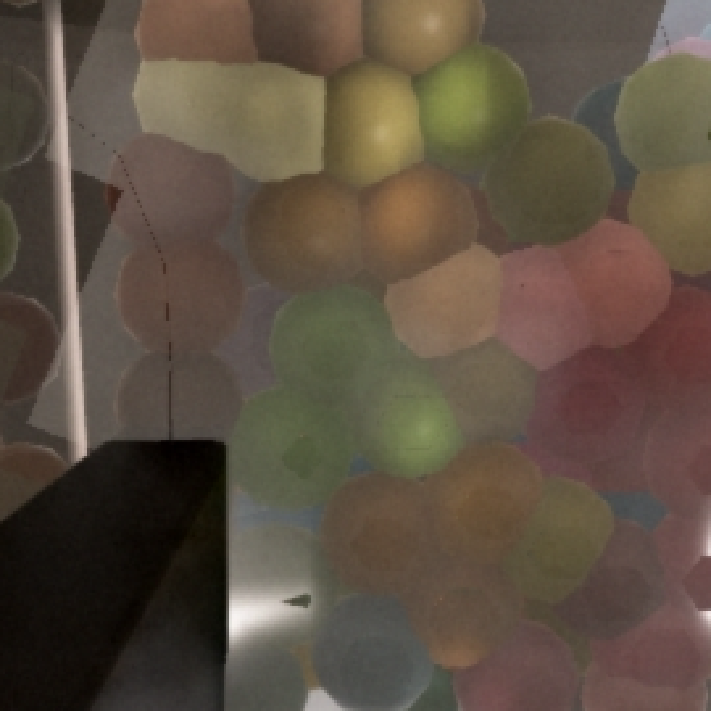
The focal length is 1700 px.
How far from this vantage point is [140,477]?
90mm

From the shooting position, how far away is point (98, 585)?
0.08m

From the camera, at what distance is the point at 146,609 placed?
0.248 feet

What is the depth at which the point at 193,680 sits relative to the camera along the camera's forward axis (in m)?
0.09

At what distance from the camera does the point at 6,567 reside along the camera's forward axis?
3.09 inches

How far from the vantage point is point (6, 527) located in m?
0.08
